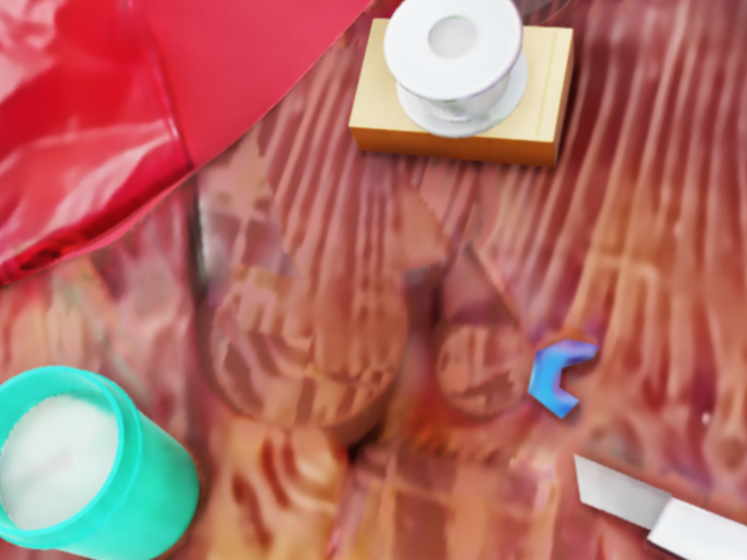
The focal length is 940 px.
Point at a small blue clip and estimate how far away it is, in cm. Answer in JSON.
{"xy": [545, 370], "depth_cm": 36.6}
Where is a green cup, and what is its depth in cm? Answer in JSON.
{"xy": [49, 416], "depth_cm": 34.0}
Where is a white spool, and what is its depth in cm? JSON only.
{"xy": [470, 49], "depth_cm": 36.8}
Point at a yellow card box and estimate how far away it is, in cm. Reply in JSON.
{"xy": [524, 143], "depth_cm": 38.4}
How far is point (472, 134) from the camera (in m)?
0.385
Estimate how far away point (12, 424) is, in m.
0.337
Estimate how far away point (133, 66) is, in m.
0.406
